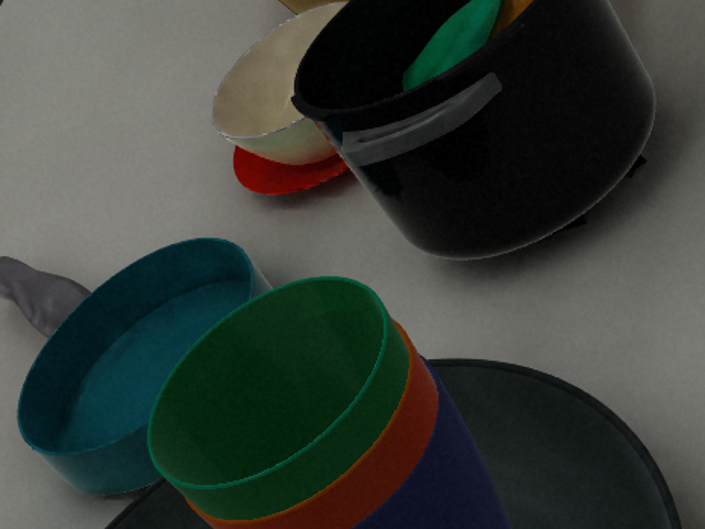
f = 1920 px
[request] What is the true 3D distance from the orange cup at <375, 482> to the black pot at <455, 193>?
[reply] 18.1 cm
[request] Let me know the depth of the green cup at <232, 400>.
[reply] 57.0 cm
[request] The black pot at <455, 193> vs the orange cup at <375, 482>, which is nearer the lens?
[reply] the orange cup
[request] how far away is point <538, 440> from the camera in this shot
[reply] 60.9 cm
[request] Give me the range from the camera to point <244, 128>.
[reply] 83.3 cm
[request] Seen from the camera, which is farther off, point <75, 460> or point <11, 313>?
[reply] point <11, 313>
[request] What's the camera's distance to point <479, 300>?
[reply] 70.1 cm
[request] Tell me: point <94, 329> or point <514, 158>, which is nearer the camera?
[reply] point <514, 158>
